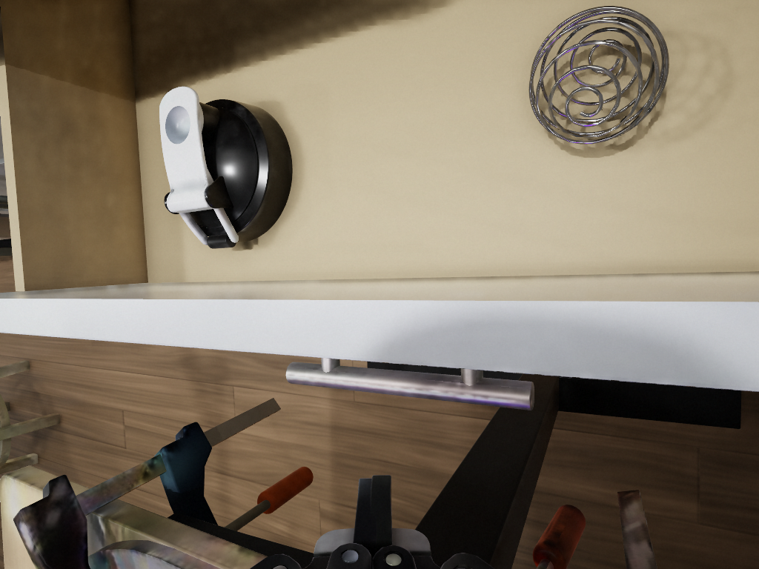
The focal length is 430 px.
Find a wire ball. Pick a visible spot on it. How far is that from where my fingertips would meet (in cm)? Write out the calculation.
Where the fingertips would meet: pixel (374, 500), depth ≈ 16.7 cm
Wire ball: pixel (665, 70), depth ≈ 16.7 cm
Forward = object depth - fingertip depth = 16.7 - 16.7 = 0.0 cm
Right of the fingertips ≈ 11.3 cm
Down from the fingertips ≈ -16.6 cm
Straight-line distance = sqrt(forward^2 + right^2 + down^2) = sqrt(0.0^2 + 11.3^2 + (-16.6)^2) = 20.1 cm
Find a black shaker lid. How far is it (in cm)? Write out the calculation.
Location: (210, 179)
Edges: (223, 99), (231, 247)
Size in the image = sqrt((231 - 223)^2 + (247 - 99)^2) = 148 px
Actual size ≈ 9.8 cm
Depth = focal length * actual size / size in the image = 430 * 9.8 / 148 = 28.5 cm
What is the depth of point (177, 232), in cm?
34.6
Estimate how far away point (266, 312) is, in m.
0.148
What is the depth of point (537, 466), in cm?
54.9
